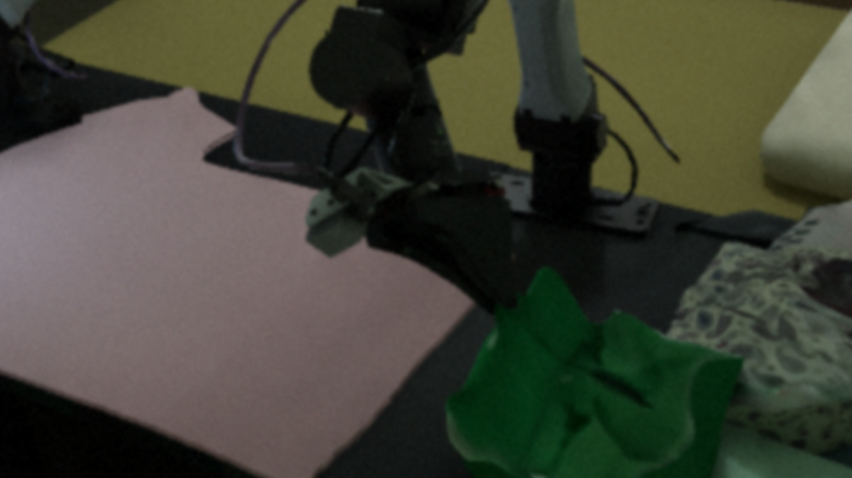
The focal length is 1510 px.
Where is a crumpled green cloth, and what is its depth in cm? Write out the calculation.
Position in the image: (574, 418)
Opposite edges: (476, 362), (713, 472)
Apparent size = √((713 − 476)² + (472 − 362)²) = 261 px
Real size ≈ 19.8 cm
Distance = focal length × real size / apparent size = 1510 × 19.8 / 261 = 114.6 cm
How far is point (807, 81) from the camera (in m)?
2.284
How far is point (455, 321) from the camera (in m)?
1.467
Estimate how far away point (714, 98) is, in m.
2.443
